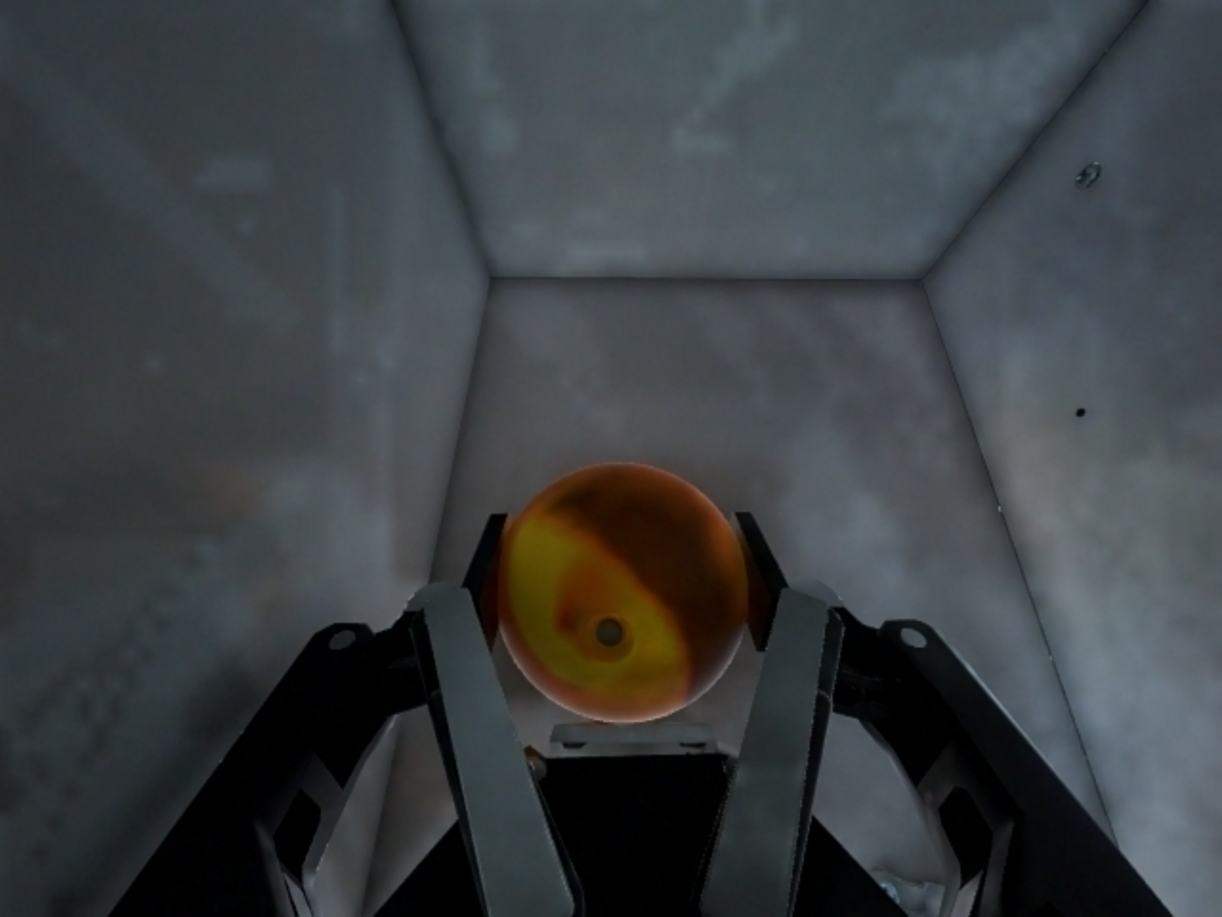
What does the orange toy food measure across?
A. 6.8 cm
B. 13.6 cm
A.
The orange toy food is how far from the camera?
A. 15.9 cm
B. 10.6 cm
B.
